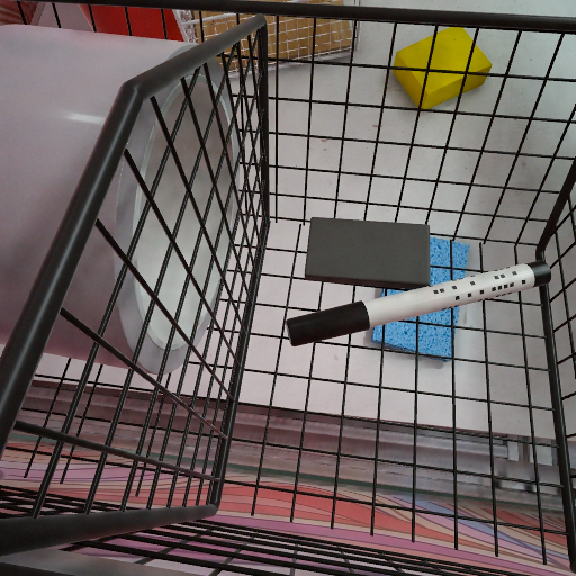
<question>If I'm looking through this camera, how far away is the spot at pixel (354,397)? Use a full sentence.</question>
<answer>From where the picture was taken, the spot at pixel (354,397) is about 0.402 meters away.</answer>
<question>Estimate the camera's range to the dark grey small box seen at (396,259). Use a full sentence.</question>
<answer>From the lens, the dark grey small box seen at (396,259) is about 0.165 meters away.</answer>
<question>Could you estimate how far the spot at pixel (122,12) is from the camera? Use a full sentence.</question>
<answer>The scene depth at the spot at pixel (122,12) is 0.440 meters.</answer>
